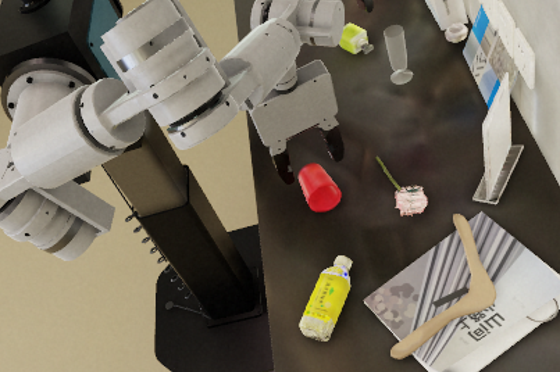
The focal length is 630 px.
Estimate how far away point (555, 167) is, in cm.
121.7
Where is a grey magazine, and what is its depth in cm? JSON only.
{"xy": [457, 353], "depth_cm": 105.7}
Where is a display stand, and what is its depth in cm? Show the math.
Position in the image: (507, 154)
Edge pixels: (494, 203), (508, 93)
Apparent span = √((508 - 494)² + (203 - 93)²) = 111 px
Physical span ≈ 21.6 cm
Distance = focal length × physical span / apparent span = 630 × 21.6 / 111 = 122.6 cm
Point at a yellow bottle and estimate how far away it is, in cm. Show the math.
Position in the image: (327, 296)
Edge pixels: (311, 338), (342, 265)
Apparent span = √((342 - 311)² + (338 - 265)²) = 79 px
Physical span ≈ 15.6 cm
Distance = focal length × physical span / apparent span = 630 × 15.6 / 79 = 124.4 cm
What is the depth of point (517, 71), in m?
1.262
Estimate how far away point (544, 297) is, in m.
1.076
